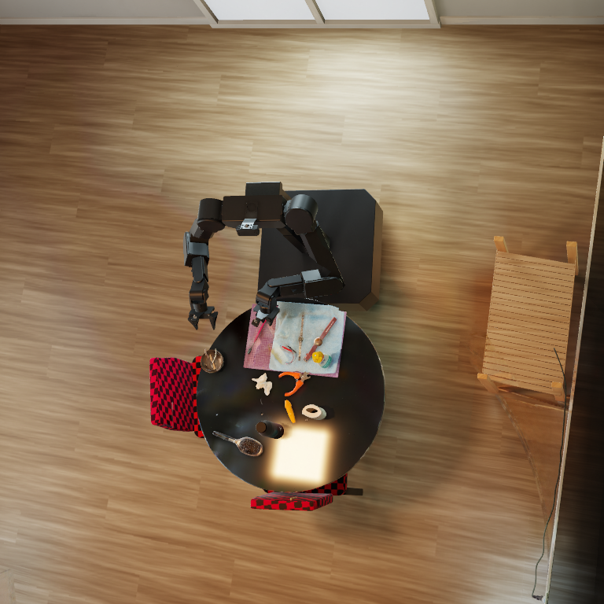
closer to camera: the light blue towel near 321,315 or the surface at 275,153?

The light blue towel near 321,315.

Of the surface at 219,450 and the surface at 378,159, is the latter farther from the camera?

Yes.

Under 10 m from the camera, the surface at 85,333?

Yes.

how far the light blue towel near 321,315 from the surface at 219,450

0.8 m.

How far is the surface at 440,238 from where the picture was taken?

5.1 m.

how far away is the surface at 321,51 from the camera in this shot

5.5 m.

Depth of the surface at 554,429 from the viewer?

4.8 m.

